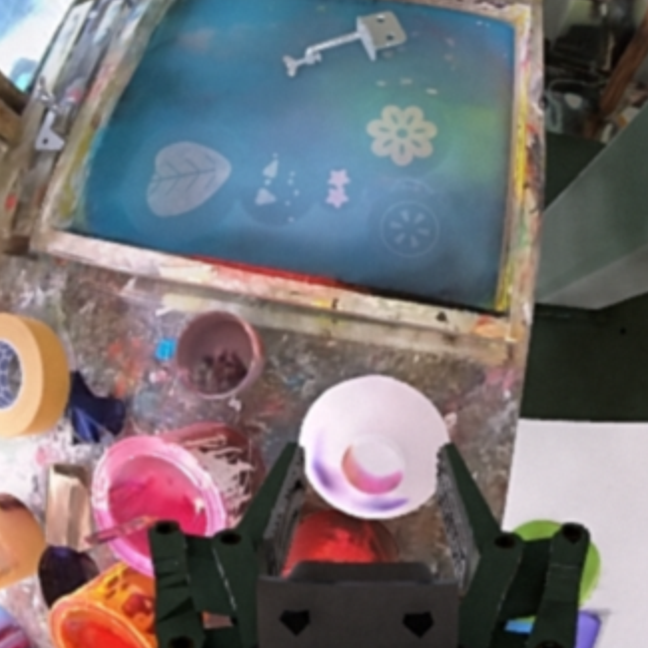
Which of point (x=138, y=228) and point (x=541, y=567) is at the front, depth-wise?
point (x=541, y=567)
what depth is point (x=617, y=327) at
about 70cm
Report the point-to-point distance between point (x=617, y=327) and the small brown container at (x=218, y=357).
about 67cm
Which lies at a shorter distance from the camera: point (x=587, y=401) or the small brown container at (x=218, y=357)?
the small brown container at (x=218, y=357)
